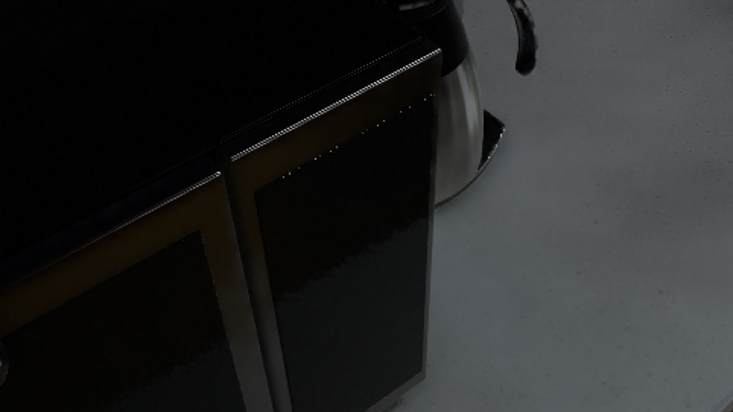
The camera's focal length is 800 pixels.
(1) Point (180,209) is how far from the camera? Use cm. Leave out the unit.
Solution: 33.2
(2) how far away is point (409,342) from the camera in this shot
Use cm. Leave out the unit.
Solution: 54.7
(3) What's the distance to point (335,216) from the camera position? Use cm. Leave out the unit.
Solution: 40.9
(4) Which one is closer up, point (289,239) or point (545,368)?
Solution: point (289,239)
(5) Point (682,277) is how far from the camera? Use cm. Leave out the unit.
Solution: 68.9
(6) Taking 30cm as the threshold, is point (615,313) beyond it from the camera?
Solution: yes
